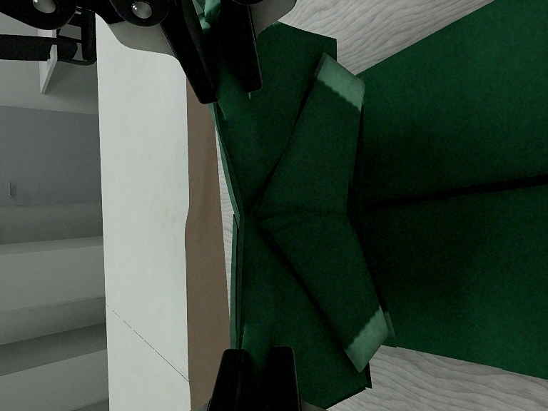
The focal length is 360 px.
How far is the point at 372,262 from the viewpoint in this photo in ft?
0.583

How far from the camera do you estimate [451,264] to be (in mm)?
184

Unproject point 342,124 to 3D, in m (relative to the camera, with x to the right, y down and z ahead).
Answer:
(0.033, -0.038, 0.171)

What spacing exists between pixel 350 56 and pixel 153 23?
0.187 meters

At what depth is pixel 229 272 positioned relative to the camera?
1.274ft

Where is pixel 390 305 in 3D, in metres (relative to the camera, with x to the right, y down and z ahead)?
(0.069, 0.059, 0.214)

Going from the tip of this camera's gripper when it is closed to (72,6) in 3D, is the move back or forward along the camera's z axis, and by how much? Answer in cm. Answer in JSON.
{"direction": "back", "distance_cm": 3.7}

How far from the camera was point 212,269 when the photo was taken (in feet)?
2.038

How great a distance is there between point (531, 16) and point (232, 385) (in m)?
0.184

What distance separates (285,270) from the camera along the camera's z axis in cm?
15.0

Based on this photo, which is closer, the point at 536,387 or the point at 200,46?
the point at 200,46

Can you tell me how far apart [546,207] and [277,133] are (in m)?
0.116

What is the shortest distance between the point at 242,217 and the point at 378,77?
0.130 metres

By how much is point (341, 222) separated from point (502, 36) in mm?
110

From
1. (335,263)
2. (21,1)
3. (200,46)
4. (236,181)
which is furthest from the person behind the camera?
(335,263)

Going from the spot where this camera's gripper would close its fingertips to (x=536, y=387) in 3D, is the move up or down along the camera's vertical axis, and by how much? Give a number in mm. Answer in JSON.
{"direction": "down", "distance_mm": 29}

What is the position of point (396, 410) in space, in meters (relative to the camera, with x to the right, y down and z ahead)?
(0.076, 0.127, 0.225)

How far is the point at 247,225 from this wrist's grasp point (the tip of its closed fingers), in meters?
0.057

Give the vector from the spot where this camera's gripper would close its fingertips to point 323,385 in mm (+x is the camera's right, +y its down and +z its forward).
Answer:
(25, 21, 37)

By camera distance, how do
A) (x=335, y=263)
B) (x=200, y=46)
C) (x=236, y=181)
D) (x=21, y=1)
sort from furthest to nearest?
(x=335, y=263), (x=236, y=181), (x=200, y=46), (x=21, y=1)

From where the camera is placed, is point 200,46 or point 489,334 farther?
point 489,334

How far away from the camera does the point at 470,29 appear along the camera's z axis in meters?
0.173

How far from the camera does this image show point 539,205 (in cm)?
15.2

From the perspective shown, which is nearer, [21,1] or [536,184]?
[21,1]

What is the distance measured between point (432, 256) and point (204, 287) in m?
0.518

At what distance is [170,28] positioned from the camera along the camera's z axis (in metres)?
0.089

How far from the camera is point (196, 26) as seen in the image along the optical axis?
4.18 inches
